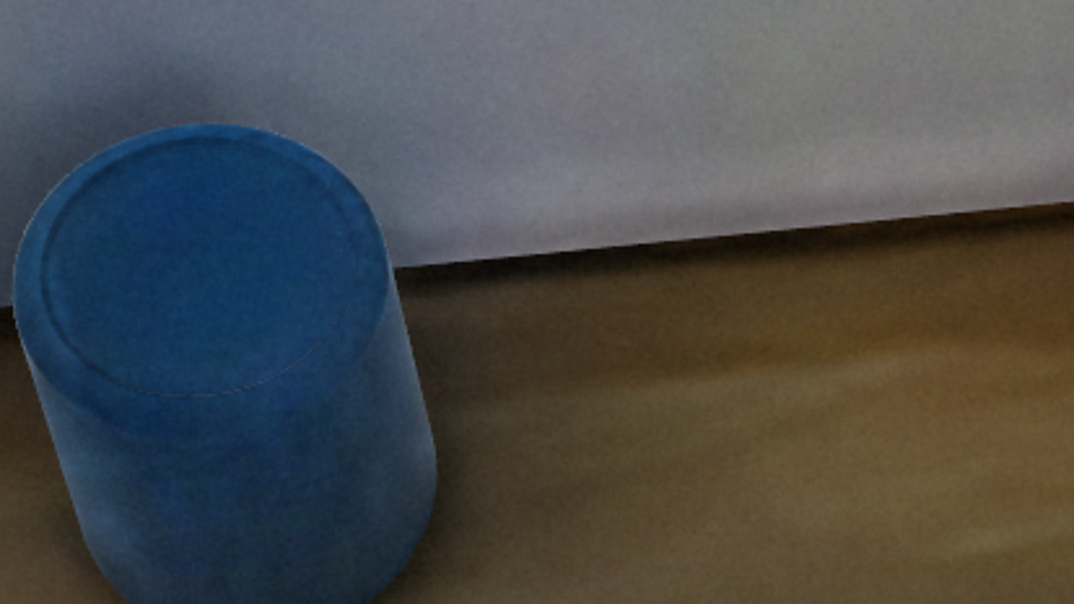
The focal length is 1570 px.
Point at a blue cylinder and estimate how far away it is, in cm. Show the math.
Pixel: (234, 377)
Edges: (52, 438), (404, 326)
Size in the image = √((404 − 52)² + (438 − 326)²) = 369 px
True size ≈ 6.2 cm
Distance from the camera = focal length × true size ÷ size in the image = 1570 × 6.2 ÷ 369 = 26.4 cm
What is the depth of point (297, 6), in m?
0.283
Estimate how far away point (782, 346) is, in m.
0.365
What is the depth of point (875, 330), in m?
0.369
